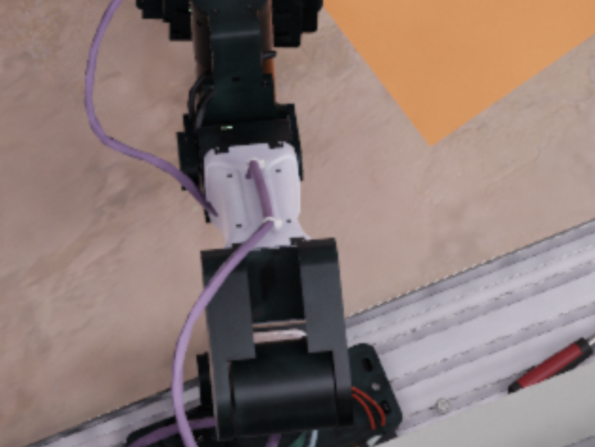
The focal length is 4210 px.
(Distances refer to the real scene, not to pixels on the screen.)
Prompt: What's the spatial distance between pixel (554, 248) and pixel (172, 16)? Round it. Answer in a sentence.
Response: Pixel (554, 248) and pixel (172, 16) sit about 0.4 metres from each other.

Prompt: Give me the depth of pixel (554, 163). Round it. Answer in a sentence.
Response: Looking through the camera, pixel (554, 163) is about 3.2 metres away.

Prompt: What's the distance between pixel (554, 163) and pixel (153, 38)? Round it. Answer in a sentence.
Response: In the real scene, pixel (554, 163) and pixel (153, 38) are separated by 0.3 metres, point to point.

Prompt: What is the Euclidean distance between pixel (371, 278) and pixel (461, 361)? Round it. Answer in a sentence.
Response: The distance from pixel (371, 278) to pixel (461, 361) is 0.1 metres.

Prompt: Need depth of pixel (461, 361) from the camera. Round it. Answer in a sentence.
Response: The estimated depth of pixel (461, 361) from the camera is 3.2 metres.

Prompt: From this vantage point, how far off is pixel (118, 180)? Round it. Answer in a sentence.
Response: From the viewpoint of this photo, pixel (118, 180) is 3.2 metres away.

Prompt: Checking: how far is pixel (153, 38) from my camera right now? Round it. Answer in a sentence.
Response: The camera is separated from pixel (153, 38) by 3.2 metres.

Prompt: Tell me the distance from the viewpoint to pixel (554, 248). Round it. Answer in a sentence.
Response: Pixel (554, 248) appears at a camera distance of 3.2 metres.

